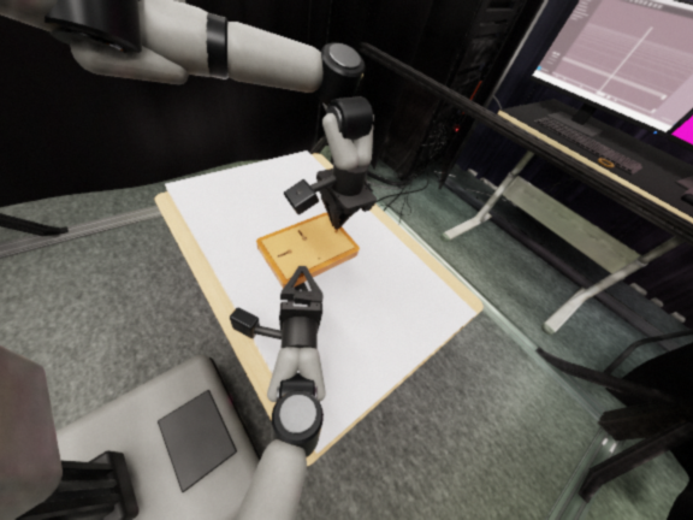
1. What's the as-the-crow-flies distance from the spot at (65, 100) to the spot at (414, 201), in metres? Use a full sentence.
The estimated distance from the spot at (414, 201) to the spot at (65, 100) is 1.97 m.
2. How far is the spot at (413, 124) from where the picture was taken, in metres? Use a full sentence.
The camera is separated from the spot at (413, 124) by 1.90 m.
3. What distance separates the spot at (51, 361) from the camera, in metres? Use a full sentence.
In camera coordinates, the spot at (51, 361) has a depth of 0.94 m.
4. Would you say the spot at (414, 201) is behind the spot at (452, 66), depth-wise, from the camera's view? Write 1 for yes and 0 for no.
1
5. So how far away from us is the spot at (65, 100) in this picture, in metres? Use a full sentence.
Measured from the camera, the spot at (65, 100) is 1.14 m away.
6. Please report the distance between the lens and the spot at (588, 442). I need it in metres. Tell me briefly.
The depth at the spot at (588, 442) is 1.20 m.
